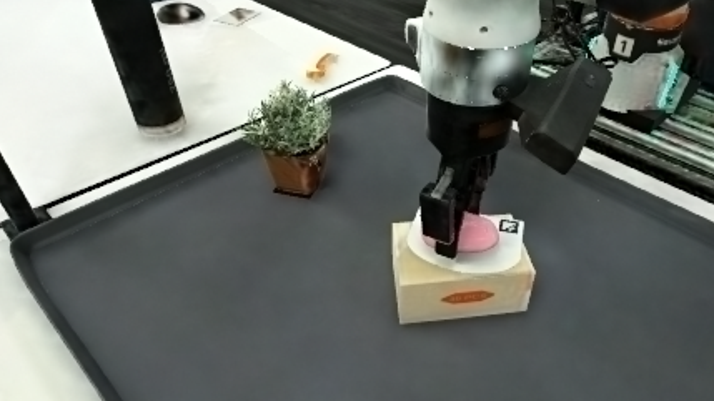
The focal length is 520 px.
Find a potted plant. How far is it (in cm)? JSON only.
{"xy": [303, 172], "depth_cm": 65.6}
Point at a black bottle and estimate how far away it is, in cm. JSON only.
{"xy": [125, 47], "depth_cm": 71.5}
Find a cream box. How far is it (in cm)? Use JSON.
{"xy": [431, 295], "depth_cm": 51.3}
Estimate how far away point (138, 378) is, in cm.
47.8
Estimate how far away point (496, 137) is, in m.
0.423
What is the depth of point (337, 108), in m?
0.863
